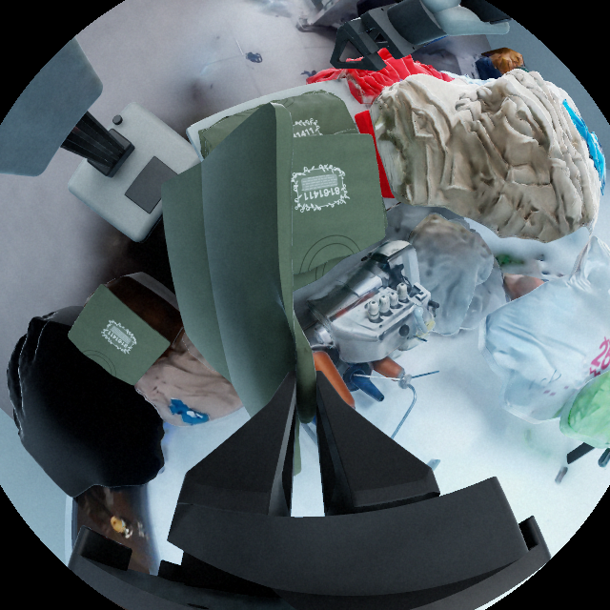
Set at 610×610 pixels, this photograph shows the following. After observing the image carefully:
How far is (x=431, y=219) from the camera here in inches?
28.99

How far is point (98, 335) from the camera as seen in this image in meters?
0.550

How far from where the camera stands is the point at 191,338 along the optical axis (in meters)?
0.342

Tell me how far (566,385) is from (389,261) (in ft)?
1.677

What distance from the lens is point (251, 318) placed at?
0.135 meters

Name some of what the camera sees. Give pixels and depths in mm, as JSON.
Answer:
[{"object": "grey overlock sewing machine", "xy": [366, 315], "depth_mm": 529}, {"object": "thread stand", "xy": [407, 377], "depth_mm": 523}]

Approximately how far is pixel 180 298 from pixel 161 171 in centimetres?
79.7

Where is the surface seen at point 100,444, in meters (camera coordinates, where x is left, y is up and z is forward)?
(0.702, -0.480, 0.529)

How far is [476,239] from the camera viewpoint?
0.705m

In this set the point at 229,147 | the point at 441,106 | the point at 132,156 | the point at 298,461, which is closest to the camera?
the point at 229,147

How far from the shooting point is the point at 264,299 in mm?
115

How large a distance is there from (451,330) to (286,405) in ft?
3.065

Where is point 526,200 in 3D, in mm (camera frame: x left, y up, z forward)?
(-414, 195, 291)

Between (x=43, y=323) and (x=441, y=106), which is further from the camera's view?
(x=43, y=323)

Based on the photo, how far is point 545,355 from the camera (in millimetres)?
272

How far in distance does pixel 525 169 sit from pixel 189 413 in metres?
1.196

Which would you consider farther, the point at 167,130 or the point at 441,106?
the point at 167,130

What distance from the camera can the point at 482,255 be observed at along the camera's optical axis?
701mm
